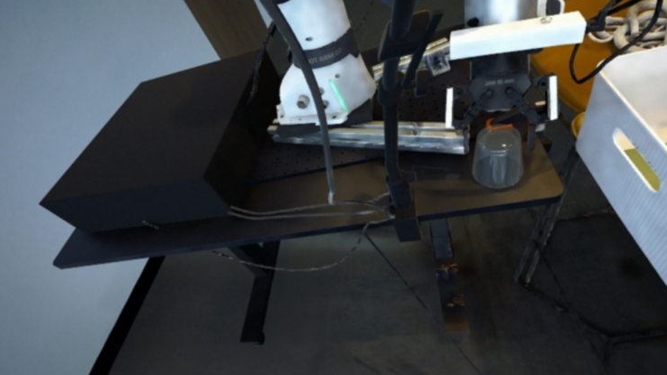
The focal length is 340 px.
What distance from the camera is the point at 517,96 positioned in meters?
0.456

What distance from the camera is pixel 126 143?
2.624ft

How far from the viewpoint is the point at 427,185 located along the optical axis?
0.582 meters

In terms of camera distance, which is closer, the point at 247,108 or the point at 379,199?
the point at 379,199

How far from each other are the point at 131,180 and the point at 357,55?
0.513 meters

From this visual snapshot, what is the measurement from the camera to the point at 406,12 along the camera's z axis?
230 mm

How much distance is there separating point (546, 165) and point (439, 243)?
0.602 metres

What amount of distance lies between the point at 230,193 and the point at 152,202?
0.539 ft

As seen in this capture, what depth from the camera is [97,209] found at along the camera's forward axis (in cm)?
73.5

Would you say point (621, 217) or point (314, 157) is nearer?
point (621, 217)

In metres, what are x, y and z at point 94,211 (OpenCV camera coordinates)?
(-0.525, 0.053, 0.745)

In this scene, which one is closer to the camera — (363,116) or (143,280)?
(363,116)

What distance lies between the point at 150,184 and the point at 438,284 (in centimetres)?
89.9

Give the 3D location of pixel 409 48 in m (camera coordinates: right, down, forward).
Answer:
(0.063, -0.115, 0.274)

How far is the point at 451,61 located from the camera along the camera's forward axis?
77.5 centimetres

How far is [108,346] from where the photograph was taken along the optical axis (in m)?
1.471

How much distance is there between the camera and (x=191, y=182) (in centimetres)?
62.6
